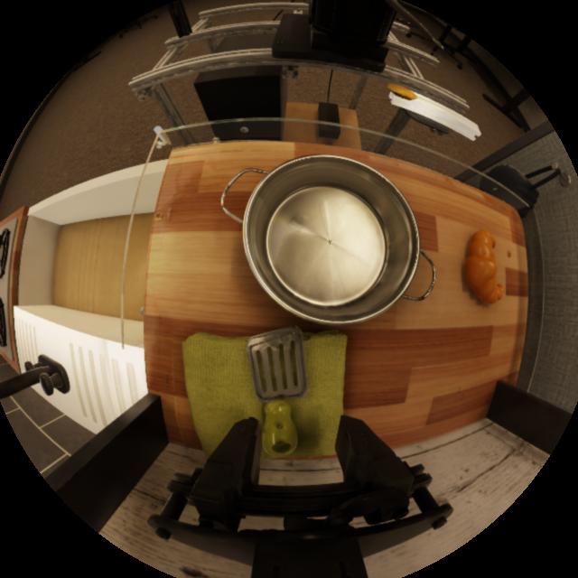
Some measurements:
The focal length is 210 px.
Query: Let me know the depth of point column 493, row 162.
Result: 18.0cm
Query: Let me know the depth of the orange croissant at column 487, row 289.
Result: 12.0cm
Query: Let me know the depth of the silver metal pot at column 330, row 257.
Result: 13.3cm
Query: Let me know the depth of point column 425, row 200.
Result: 13.7cm
Query: Let me know the depth of point column 254, row 105.
Result: 30.5cm
Query: Let me know the depth of point column 179, row 410.
Result: 12.9cm
